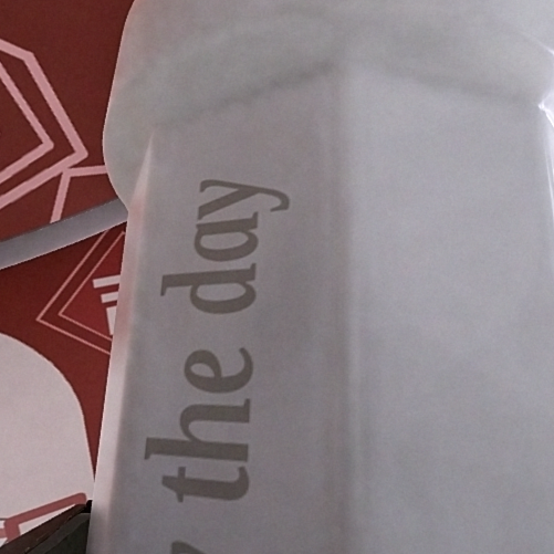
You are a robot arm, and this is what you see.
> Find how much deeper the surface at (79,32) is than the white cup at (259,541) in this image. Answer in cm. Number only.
9.4
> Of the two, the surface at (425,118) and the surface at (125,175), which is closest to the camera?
surface at (425,118)
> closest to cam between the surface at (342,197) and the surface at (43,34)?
surface at (342,197)
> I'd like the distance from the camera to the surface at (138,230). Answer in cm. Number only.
8.2
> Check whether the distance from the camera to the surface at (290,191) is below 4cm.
no
